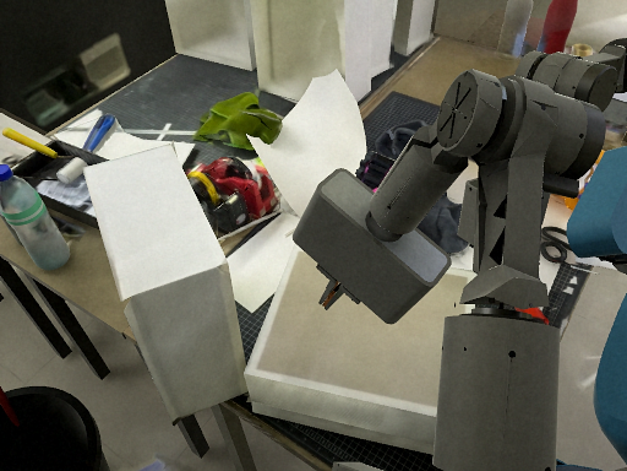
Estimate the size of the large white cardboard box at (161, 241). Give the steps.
Physical span ~ 39.4 cm
Endpoints: (136, 153), (210, 406)
Span in pixels = sqrt((210 - 136)**2 + (406 - 153)**2) = 264 px
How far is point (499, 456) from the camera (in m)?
0.300
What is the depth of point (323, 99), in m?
1.322
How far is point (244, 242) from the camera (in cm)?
107.4
